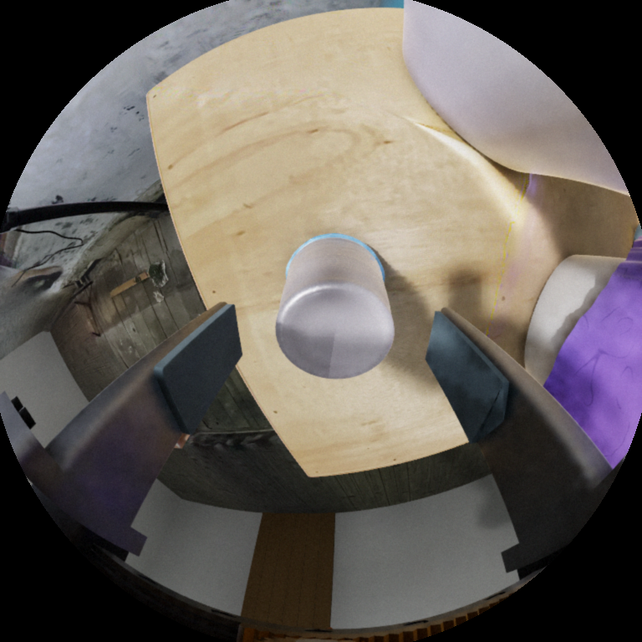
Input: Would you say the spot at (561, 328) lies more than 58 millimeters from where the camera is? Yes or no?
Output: Yes
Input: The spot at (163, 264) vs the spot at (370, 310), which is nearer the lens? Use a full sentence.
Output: In the comparison between the spot at (163, 264) and the spot at (370, 310), the closer to the camera is the spot at (370, 310).
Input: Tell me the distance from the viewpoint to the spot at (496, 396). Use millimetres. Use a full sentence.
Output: From the viewpoint of this photo, the spot at (496, 396) is 38 millimeters away.
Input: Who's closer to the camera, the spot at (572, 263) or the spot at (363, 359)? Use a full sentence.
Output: Between the spot at (363, 359) and the spot at (572, 263), the nearer to the camera turns out to be the spot at (363, 359).
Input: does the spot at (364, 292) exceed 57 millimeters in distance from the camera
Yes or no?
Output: Yes
